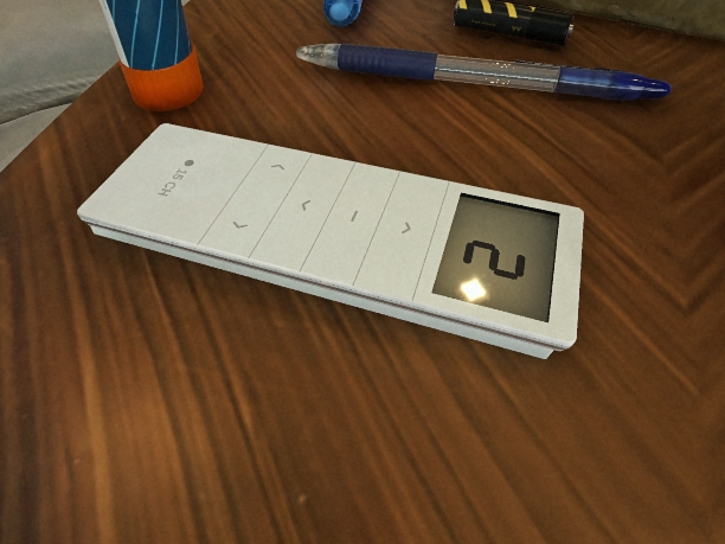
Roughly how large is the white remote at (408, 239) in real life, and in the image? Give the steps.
Actual size ≈ 12.8 cm
Edge pixels: (119, 167), (579, 282)
Size in the image = √((579 − 119)² + (282 − 167)²) = 474 px
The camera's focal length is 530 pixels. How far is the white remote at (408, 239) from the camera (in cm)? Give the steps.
Depth = focal length × actual size / size in the image = 530 × 12.8 / 474 = 14.3 cm
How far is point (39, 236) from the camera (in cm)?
15.9
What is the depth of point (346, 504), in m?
0.107
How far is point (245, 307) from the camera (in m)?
0.140
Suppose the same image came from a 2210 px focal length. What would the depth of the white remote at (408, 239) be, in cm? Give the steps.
Depth = focal length × actual size / size in the image = 2210 × 12.8 / 474 = 59.7 cm
